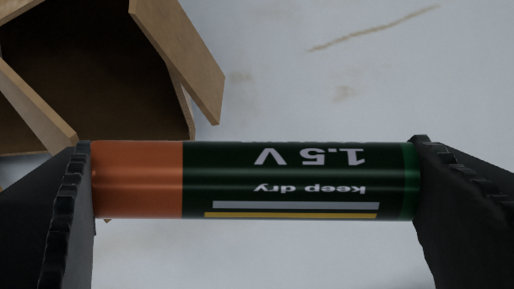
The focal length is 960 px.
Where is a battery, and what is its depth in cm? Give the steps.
Location: (253, 172)
Edges: (91, 179), (420, 181)
Size in pixels = √((420 − 91)² + (181 − 179)²) = 329 px
True size ≈ 4.1 cm
Depth = focal length × true size ÷ size in pixels = 960 × 4.1 ÷ 329 = 12.0 cm
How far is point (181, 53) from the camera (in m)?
0.175
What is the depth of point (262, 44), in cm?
24.2
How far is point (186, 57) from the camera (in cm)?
17.7
